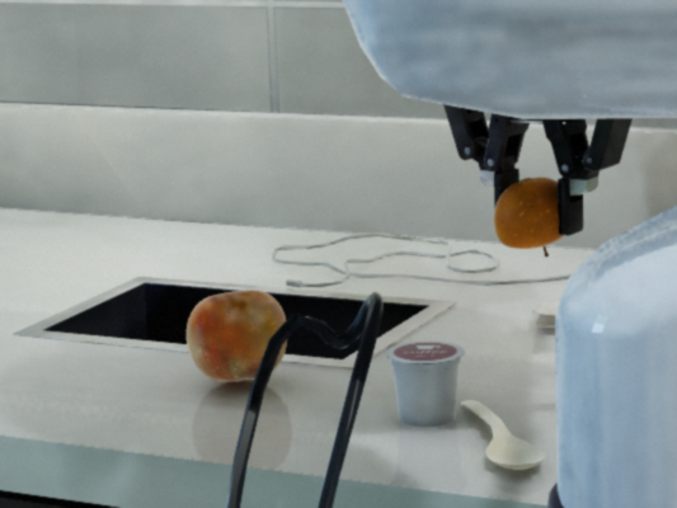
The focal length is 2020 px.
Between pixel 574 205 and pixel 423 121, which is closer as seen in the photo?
pixel 574 205

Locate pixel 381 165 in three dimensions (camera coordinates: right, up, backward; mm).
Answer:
(38, 79, -1801)

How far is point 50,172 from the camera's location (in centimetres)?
196.0

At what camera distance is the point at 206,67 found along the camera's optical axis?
73.73 inches

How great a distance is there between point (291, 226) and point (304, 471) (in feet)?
2.16

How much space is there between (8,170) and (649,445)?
1.38 metres

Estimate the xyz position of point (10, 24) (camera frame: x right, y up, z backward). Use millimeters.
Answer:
(-317, 222, -1956)

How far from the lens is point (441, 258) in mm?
1721

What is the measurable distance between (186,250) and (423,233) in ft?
0.69

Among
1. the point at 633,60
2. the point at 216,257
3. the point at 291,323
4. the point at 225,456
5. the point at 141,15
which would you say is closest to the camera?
the point at 633,60

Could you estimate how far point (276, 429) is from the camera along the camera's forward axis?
1296mm

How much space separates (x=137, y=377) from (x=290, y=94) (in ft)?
1.61

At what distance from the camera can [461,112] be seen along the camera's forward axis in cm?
133.2

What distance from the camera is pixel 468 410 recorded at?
1319mm

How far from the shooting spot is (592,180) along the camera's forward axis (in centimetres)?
129.7

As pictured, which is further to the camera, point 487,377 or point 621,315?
point 487,377

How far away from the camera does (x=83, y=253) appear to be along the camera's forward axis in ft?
5.89

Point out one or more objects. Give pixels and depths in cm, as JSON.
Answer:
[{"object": "coffee pod", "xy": [415, 390], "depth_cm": 128.1}, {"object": "orange", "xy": [515, 226], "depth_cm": 130.6}, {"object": "white spoon", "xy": [502, 441], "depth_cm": 123.5}]
